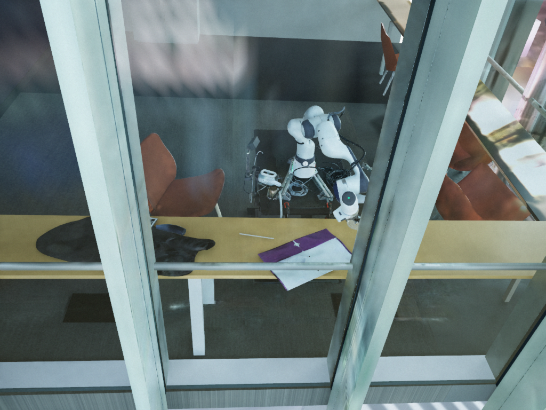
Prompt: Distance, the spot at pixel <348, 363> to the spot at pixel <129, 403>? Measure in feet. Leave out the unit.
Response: 4.4

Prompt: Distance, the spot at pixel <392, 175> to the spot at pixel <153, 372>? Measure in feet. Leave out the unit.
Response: 4.8

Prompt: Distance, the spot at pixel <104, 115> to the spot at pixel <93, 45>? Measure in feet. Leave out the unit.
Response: 0.7

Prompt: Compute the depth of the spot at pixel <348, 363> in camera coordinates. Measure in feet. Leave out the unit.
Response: 7.8

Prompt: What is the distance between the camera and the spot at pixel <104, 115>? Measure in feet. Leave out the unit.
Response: 4.4

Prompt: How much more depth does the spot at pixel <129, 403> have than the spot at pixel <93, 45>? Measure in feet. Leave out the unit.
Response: 5.0

